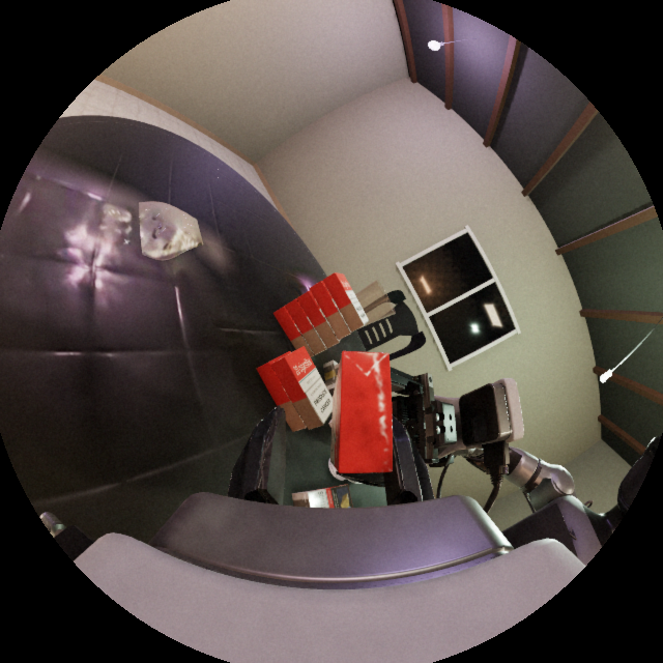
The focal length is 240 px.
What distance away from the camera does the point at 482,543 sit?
0.043ft

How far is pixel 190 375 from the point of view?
0.191 metres

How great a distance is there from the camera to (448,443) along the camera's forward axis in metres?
0.154

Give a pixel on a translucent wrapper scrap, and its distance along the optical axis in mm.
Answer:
(165,228), 216 mm

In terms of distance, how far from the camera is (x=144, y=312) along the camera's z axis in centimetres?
17.0

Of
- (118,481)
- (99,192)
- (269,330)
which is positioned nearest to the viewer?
(118,481)

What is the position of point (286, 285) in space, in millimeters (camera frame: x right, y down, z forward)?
(-89, -91, 459)

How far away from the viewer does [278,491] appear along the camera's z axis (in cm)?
8.8

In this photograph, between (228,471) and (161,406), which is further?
(228,471)

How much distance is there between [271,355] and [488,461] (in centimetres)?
27.9

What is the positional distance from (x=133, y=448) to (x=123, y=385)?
0.154 ft

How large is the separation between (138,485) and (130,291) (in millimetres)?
162

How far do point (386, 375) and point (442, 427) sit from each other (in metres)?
0.096

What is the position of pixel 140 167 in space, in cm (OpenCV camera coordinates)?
(-27.0, -23.2, 20.2)

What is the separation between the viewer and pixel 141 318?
0.165 metres

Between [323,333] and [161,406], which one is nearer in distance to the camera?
[161,406]

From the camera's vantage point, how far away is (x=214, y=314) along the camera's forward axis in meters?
0.255

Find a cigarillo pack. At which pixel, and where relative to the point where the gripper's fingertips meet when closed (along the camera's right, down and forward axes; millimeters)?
(371, 413), offset (17, -8, -29)

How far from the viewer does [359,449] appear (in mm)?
89
